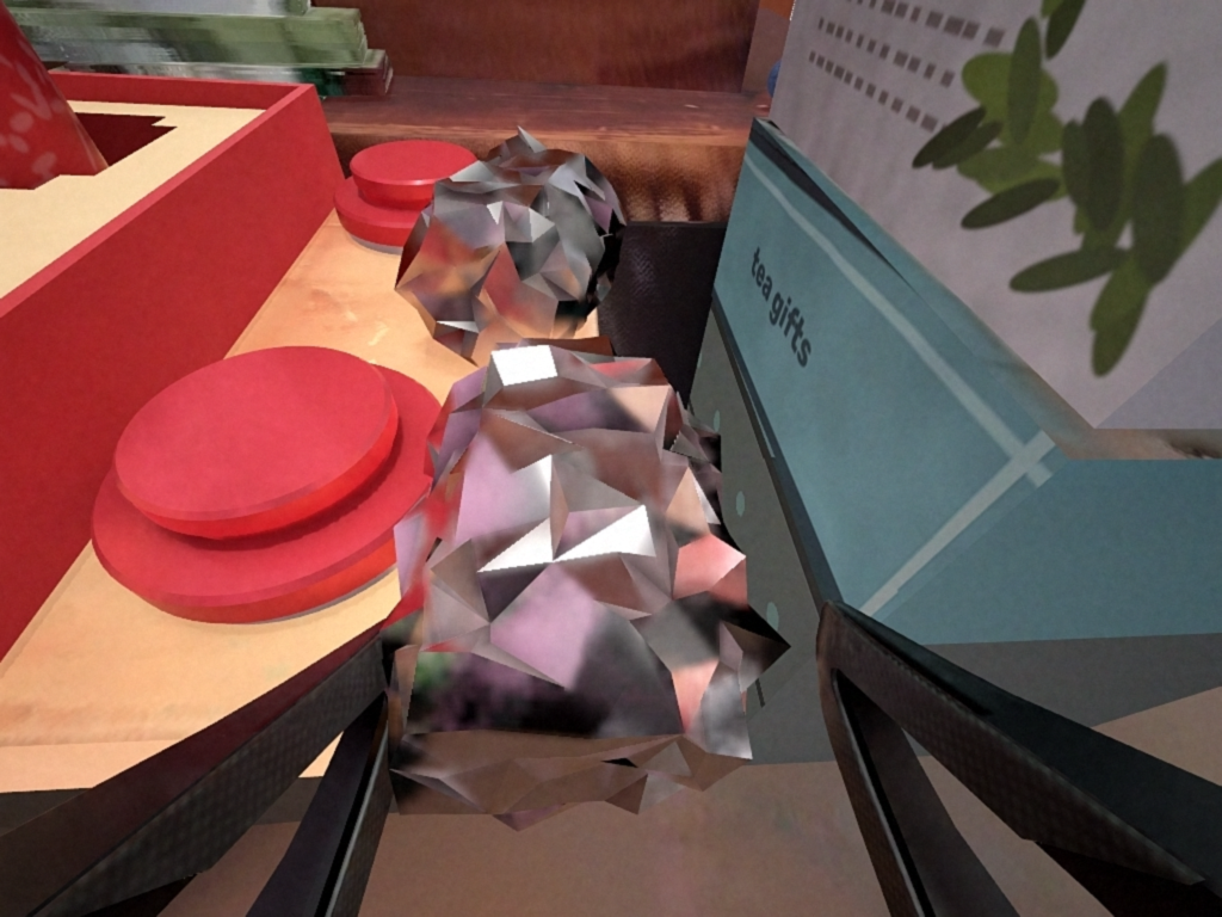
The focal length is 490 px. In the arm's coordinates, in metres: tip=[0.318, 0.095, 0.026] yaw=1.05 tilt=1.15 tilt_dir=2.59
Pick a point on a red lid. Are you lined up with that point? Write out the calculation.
Red lid: pixel (241, 504)
Going straight down, the gripper lands at: (603, 693)
Error right in the picture ≈ -0.086 m
Error up in the picture ≈ 0.034 m
Picture right, in the arm's axes = (cos(yaw), sin(yaw)) = (cos(1.05), sin(1.05)) = (0.498, 0.867)
Picture up, in the arm's axes = (-sin(yaw), cos(yaw)) = (-0.867, 0.498)
Move = error right * picture right + error up * picture up = -0.086 * (0.498, 0.867) + 0.034 * (-0.867, 0.498) = (-0.072, -0.058) m
Target = tip + move = (0.318, 0.095) + (-0.072, -0.058) = (0.246, 0.037) m
Length of the move = sqrt((-0.072)^2 + (-0.058)^2) = 0.092 m
Lined up (within 0.02 m)? 0.092 >= 0.02, so no
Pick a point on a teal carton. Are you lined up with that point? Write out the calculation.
Teal carton: pixel (898, 425)
Going straight down, the gripper lands at: (603, 693)
Error right in the picture ≈ 0.122 m
Error up in the picture ≈ 0.099 m
Picture right, in the arm's axes = (cos(yaw), sin(yaw)) = (cos(1.05), sin(1.05)) = (0.498, 0.867)
Picture up, in the arm's axes = (-sin(yaw), cos(yaw)) = (-0.867, 0.498)
Move = error right * picture right + error up * picture up = 0.122 * (0.498, 0.867) + 0.099 * (-0.867, 0.498) = (-0.025, 0.155) m
Target = tip + move = (0.318, 0.095) + (-0.025, 0.155) = (0.293, 0.250) m
Length of the move = sqrt((-0.025)^2 + 0.155^2) = 0.157 m
Lined up (within 0.02 m)? 0.157 >= 0.02, so no
